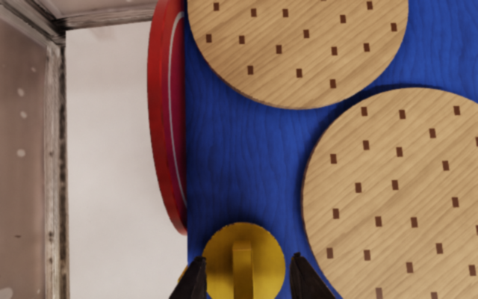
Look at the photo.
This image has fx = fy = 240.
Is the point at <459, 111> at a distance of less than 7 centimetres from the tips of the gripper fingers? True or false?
False.
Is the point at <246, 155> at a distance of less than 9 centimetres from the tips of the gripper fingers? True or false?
True.
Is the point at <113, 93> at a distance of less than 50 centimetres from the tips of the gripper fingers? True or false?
True.
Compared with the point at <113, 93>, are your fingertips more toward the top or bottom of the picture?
Bottom.
